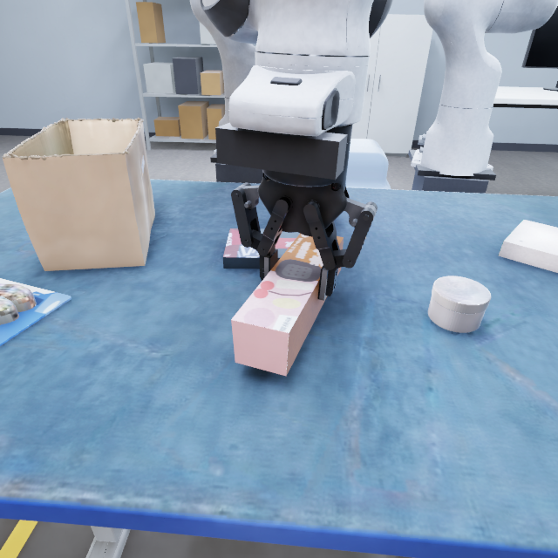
The distance from the camera to pixel (x=458, y=525) is 26.0 cm.
Pixel (x=314, y=254) appears at a camera distance of 44.5 cm.
In camera coordinates, pixel (x=314, y=354) has a depth of 39.9 cm.
